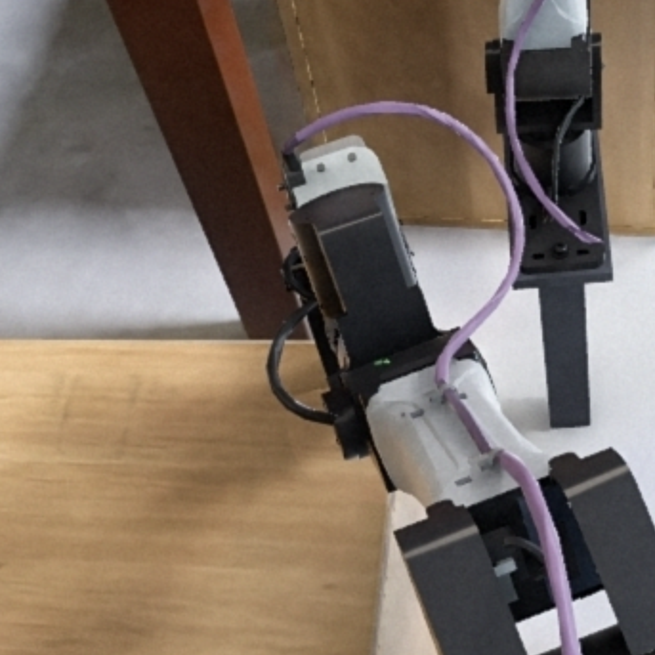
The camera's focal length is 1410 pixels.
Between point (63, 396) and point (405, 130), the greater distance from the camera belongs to point (405, 130).
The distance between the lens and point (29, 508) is 1012 mm.
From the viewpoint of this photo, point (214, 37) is 1189 mm away.
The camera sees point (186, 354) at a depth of 1068 mm.
